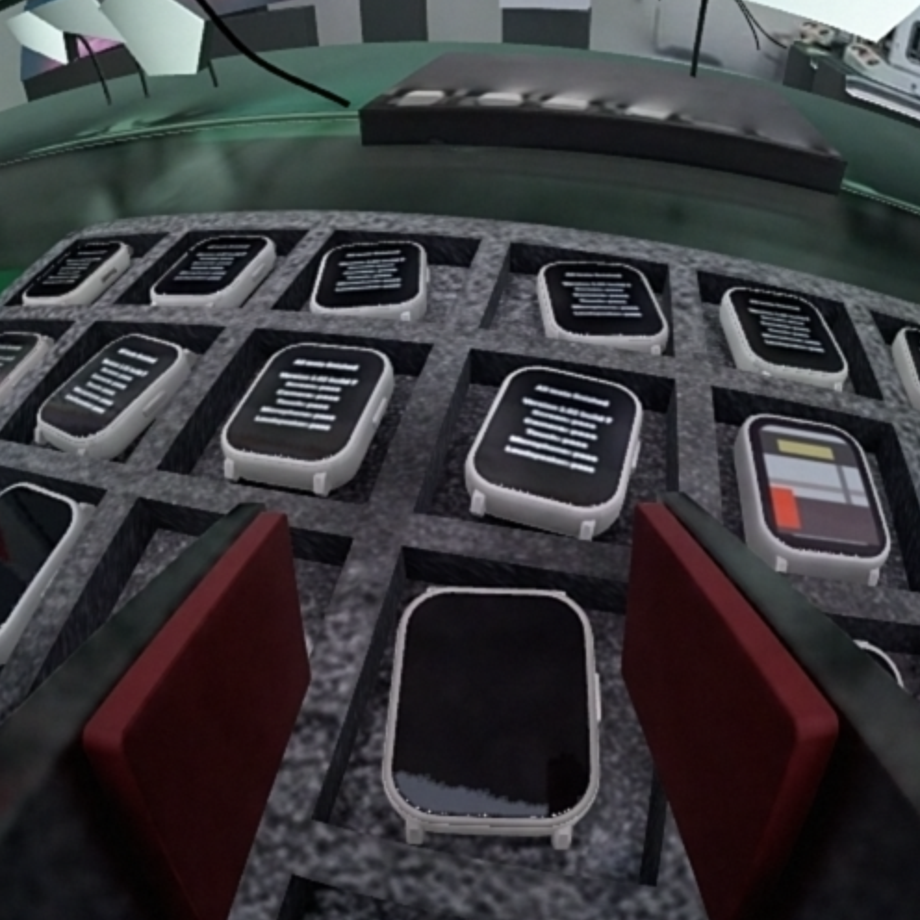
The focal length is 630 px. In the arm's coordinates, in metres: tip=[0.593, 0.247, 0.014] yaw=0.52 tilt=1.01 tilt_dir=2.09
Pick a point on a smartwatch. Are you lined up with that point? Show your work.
Smartwatch: pixel (520, 772)
Where the gripper would land, going straight down: (467, 716)
Offset right in the image ≈ 0.009 m
Offset up in the image ≈ -0.011 m
Image right, in the arm's axes = (cos(yaw), sin(yaw)) = (cos(0.52), sin(0.52)) = (0.868, 0.497)
Image up, in the arm's axes = (-sin(yaw), cos(yaw)) = (-0.497, 0.868)
Move = offset right * image right + offset up * image up = 0.009 * (0.868, 0.497) + (-0.011) * (-0.497, 0.868) = (0.013, -0.005) m
Goal = tip + move = (0.593, 0.247) + (0.013, -0.005) = (0.606, 0.242) m
Length of the move = sqrt(0.013^2 + (-0.005)^2) = 0.014 m
Lined up (within 0.02 m)? 0.014 < 0.02, so yes
